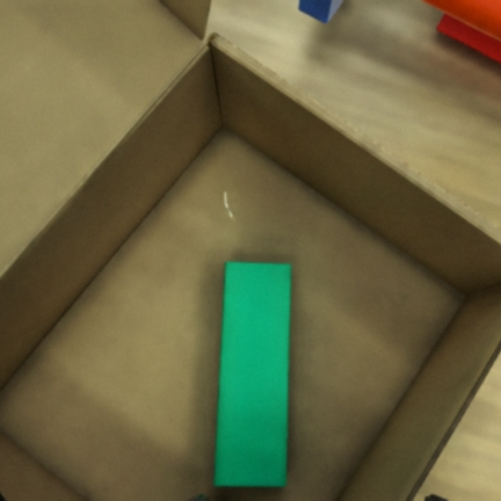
What would the green block at (248, 297) measure tip to tip? Round it. Don't use digits.
Four inches
Would the green block at (248, 297) make it through a 0.52 inches-wide passage? Reply YES or NO.
NO
Tell me how far into the scene the green block at (248, 297) sits, measured from the camera. Round it. Don't use digits.
Ten inches
